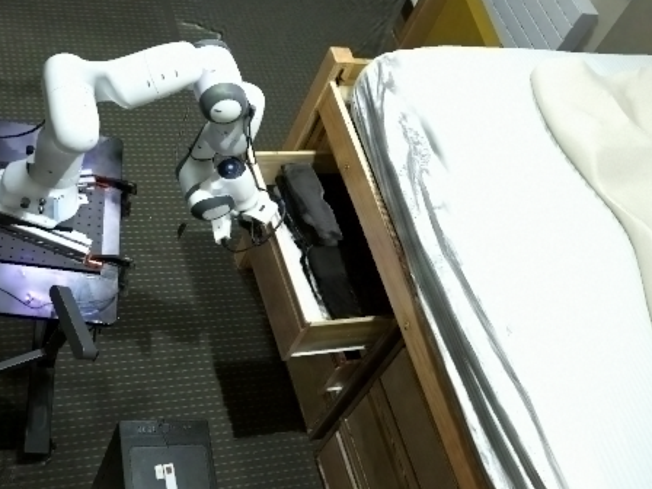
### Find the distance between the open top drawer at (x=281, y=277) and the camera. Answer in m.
about 2.63 m

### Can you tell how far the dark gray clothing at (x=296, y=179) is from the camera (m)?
about 2.89 m

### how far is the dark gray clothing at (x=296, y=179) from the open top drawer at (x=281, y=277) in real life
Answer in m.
about 0.38 m

